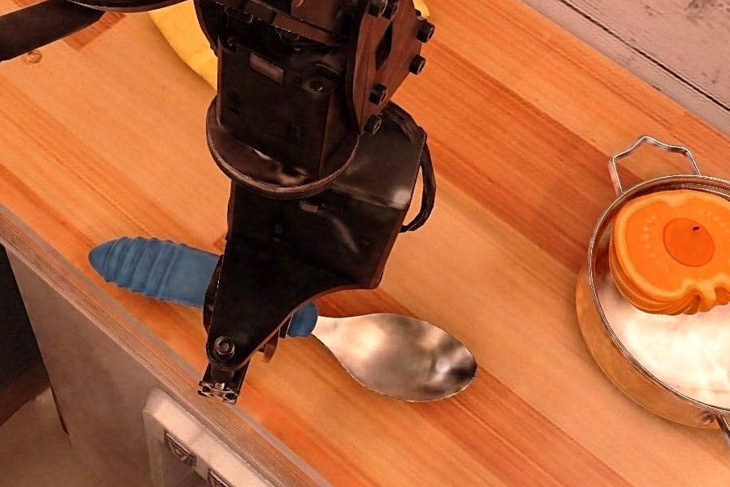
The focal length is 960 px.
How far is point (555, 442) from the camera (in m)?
0.348
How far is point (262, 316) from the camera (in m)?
0.265
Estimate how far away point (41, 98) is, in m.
0.402
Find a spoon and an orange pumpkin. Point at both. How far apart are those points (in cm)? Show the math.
Spoon: pixel (390, 344), depth ~ 33.8 cm
Orange pumpkin: pixel (676, 249), depth ~ 35.7 cm
Offset in the image plane ~ 11.3 cm
Depth offset = 35.7 - 33.8 = 1.9 cm
Straight-line distance = sqrt(offset in the image plane**2 + depth offset**2) = sqrt(11.3**2 + 1.9**2) = 11.5 cm
